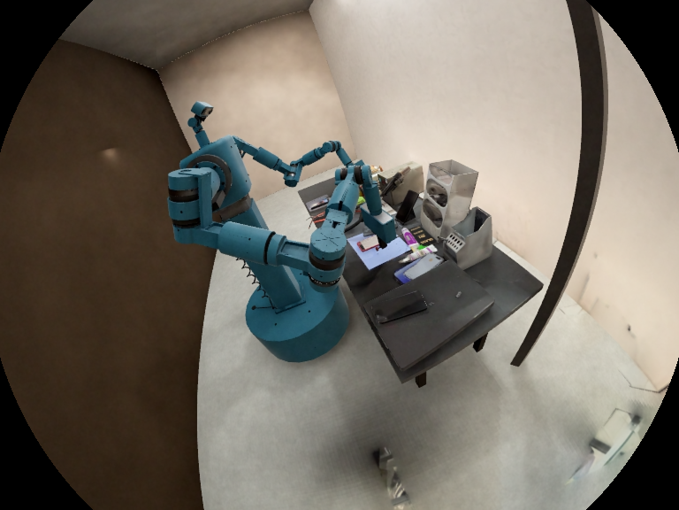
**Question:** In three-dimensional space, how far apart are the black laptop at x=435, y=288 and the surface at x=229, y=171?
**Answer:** About 0.754 metres

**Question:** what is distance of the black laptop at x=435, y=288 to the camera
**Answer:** About 0.708 metres

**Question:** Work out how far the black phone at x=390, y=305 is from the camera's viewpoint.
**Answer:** About 0.701 metres

